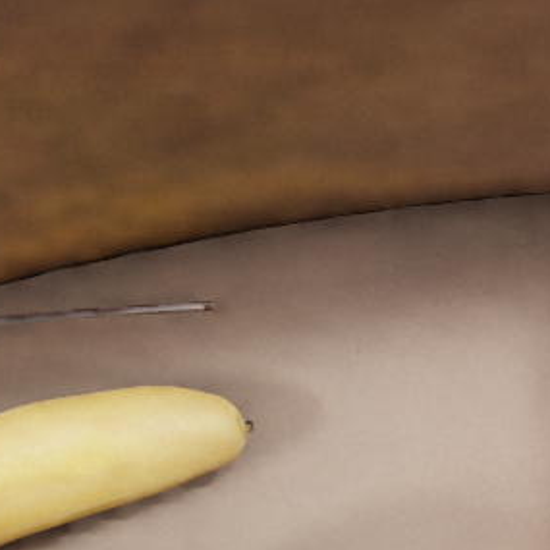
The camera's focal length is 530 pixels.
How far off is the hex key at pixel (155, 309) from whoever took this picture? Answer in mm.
Close to 146 millimetres.

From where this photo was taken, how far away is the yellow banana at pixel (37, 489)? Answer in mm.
Roughly 103 millimetres.

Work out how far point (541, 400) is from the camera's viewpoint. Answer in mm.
I'd estimate 161 millimetres.

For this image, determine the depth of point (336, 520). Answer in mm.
About 145 millimetres.

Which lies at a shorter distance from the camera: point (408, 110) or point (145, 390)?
Looks like point (408, 110).

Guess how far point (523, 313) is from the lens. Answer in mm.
Around 166 millimetres.

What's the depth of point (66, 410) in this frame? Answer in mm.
Close to 113 millimetres.

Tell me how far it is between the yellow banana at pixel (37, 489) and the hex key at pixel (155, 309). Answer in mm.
I'd say 60 millimetres.

